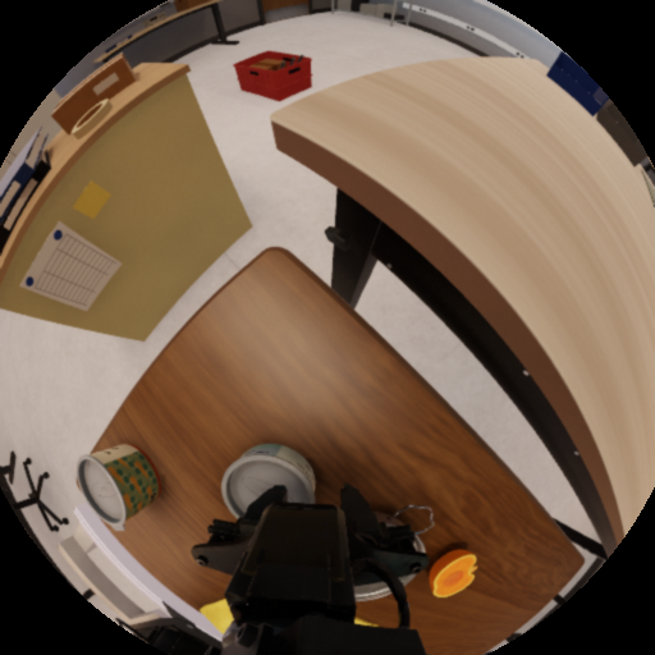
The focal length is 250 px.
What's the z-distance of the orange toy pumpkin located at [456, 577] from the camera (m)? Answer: 0.123
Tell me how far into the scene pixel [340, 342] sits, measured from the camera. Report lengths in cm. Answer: 18.5
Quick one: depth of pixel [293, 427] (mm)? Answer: 175
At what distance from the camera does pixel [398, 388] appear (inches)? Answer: 7.1
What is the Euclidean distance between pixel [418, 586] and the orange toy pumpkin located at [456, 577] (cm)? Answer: 5.0
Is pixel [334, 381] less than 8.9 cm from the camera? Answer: nope
